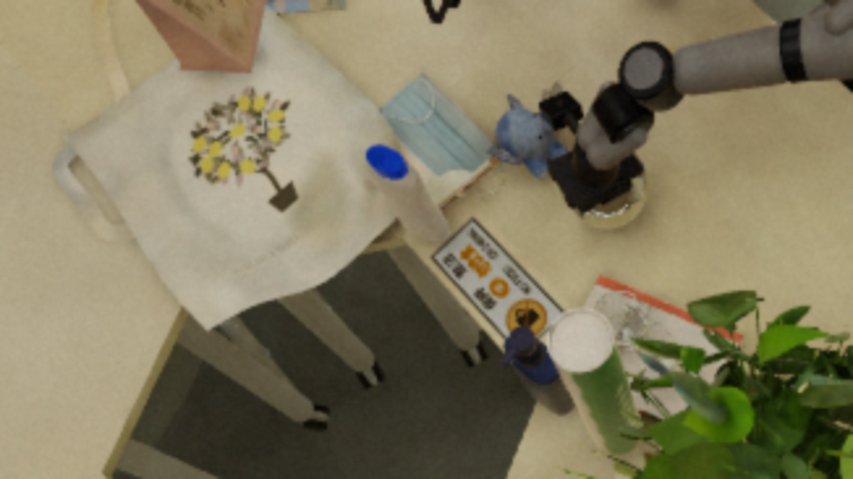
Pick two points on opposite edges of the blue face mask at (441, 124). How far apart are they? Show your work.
Real size ≈ 9.4 cm
Endpoints: (413, 153), (460, 107)
Size in pixels = √((460 − 413)² + (153 − 107)²) = 66 px
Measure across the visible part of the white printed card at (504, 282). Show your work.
Real size ≈ 9.9 cm
Endpoints: (476, 309), (528, 260)
Size in pixels = √((528 − 476)² + (309 − 260)²) = 71 px
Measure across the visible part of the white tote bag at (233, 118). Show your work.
Real size ≈ 40.1 cm
Endpoints: (122, 240), (305, 40)
Size in pixels = √((305 − 122)² + (240 − 40)²) = 271 px
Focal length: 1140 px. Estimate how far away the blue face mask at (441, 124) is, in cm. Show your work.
Distance = focal length × real size ÷ size in pixels = 1140 × 9.4 ÷ 66 = 162.4 cm
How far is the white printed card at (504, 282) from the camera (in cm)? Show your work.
Distance = focal length × real size ÷ size in pixels = 1140 × 9.9 ÷ 71 = 159.0 cm
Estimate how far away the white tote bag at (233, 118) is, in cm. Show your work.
Distance = focal length × real size ÷ size in pixels = 1140 × 40.1 ÷ 271 = 168.7 cm
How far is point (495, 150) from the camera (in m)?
1.55
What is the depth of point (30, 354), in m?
1.64
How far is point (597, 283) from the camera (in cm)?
154.8
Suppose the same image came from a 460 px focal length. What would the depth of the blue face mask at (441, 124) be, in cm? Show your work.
Distance = focal length × real size ÷ size in pixels = 460 × 9.4 ÷ 66 = 65.5 cm
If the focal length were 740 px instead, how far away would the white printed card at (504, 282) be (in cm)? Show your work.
Distance = focal length × real size ÷ size in pixels = 740 × 9.9 ÷ 71 = 103.2 cm
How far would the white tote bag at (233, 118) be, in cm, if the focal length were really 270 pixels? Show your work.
Distance = focal length × real size ÷ size in pixels = 270 × 40.1 ÷ 271 = 40.0 cm
